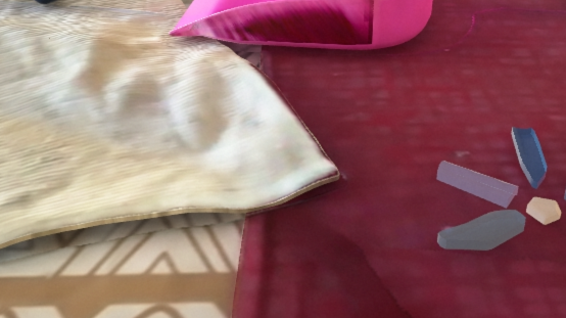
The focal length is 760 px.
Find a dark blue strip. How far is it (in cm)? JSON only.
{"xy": [528, 140], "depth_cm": 26.9}
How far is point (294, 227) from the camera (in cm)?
23.0
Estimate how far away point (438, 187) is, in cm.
25.0
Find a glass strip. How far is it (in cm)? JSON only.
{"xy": [491, 235], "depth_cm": 22.4}
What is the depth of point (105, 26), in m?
0.324
